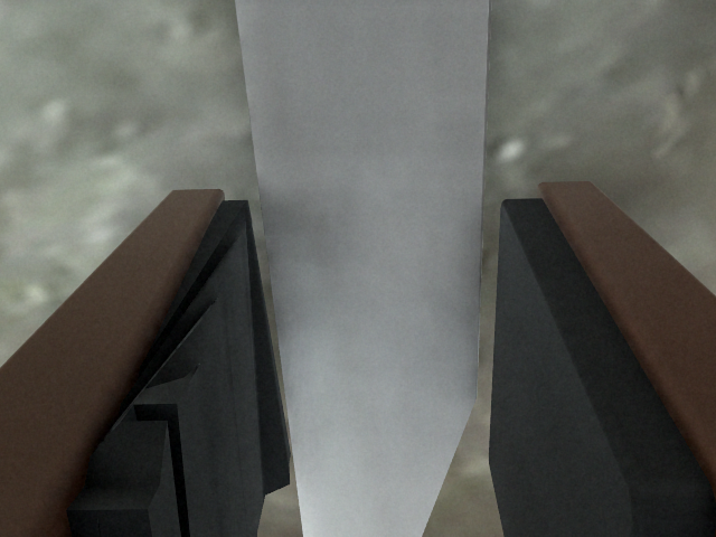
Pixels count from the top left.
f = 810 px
Question: For this photo, is the point at [388, 185] or the point at [93, 22] closer to the camera? Answer in a sentence.
Answer: Between the point at [388, 185] and the point at [93, 22], the one closer to the camera is the point at [388, 185].

Question: What's nearer the camera in this picture, the point at [369, 344] or the point at [25, 307]? Answer in a sentence.
Answer: The point at [369, 344] and the point at [25, 307] differ in depth, and the closer of them is the point at [369, 344].

Question: the point at [17, 116] further than 4 cm from cam
Answer: Yes.

Question: Estimate depth: the point at [492, 308]. In cm, please. Round it. Answer in a sentence.
Answer: Looking through the camera, the point at [492, 308] is about 11 cm away.

Question: What's the distance from my viewpoint to the point at [356, 7] in cm? Round it. Answer in a sentence.
Answer: From the lens, the point at [356, 7] is about 6 cm away.

